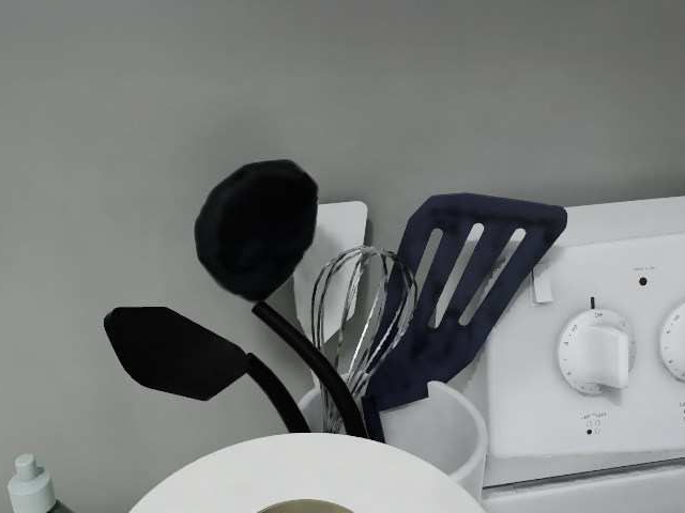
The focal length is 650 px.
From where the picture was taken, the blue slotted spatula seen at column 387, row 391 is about 0.424 m away.
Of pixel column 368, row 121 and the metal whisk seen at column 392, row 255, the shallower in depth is the metal whisk seen at column 392, row 255.
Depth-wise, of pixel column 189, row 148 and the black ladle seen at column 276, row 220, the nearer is the black ladle seen at column 276, row 220.
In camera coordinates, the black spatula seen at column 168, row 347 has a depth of 0.271 m.
